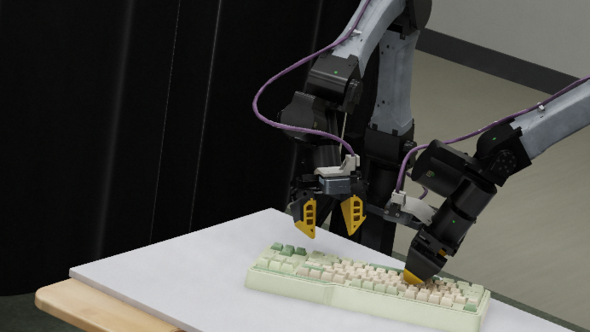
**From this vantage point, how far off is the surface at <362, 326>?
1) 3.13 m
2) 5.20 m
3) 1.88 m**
1

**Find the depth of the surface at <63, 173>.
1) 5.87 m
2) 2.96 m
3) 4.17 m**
3

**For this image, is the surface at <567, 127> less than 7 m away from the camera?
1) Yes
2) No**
1

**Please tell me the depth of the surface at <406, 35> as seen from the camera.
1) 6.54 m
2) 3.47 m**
2

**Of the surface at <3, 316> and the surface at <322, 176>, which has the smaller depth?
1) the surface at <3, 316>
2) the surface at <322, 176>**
2

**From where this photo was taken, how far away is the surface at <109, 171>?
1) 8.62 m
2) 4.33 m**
2

